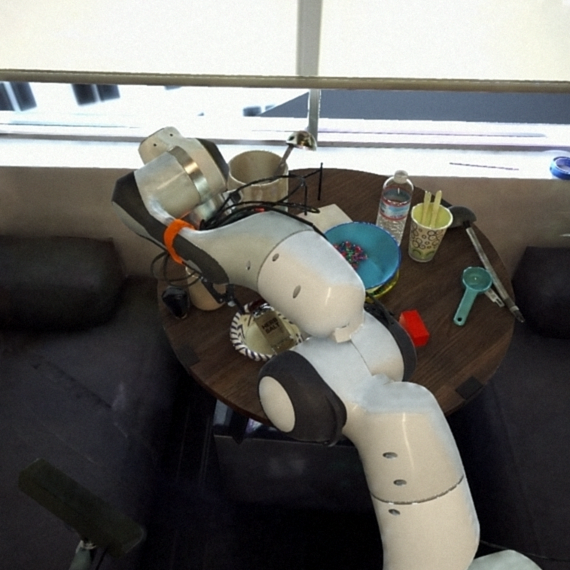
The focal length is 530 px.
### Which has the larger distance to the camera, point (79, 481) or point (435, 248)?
Point (79, 481)

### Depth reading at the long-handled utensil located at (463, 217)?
119.5 cm

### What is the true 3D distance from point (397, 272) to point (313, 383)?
55.2 cm

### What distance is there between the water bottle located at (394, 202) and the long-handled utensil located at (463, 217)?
19.8 cm

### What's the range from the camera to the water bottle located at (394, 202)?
110.5 cm

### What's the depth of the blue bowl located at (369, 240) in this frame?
113.0 cm

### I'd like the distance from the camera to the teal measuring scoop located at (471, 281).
114.6 cm

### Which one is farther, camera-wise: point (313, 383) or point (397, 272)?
Point (397, 272)

